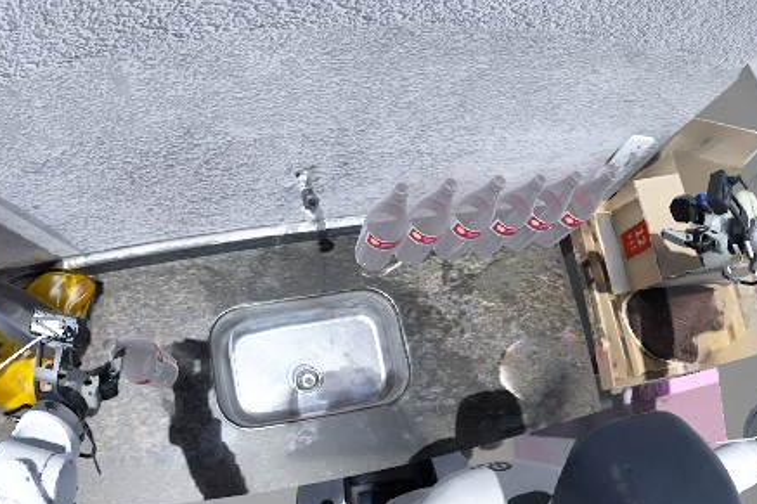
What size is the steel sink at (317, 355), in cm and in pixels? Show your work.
True size ≈ 43.6 cm
Endpoints: (211, 373), (406, 341)
Size in pixels = sqrt((406 - 211)^2 + (373 - 341)^2) = 198 px
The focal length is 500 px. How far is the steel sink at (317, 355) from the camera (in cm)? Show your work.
Distance = focal length * true size / size in pixels = 500 * 43.6 / 198 = 110.1 cm
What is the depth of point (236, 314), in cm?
107.8
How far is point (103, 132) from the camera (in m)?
0.593
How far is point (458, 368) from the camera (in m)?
1.081
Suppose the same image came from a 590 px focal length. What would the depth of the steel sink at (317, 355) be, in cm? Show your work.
Distance = focal length * true size / size in pixels = 590 * 43.6 / 198 = 129.9 cm
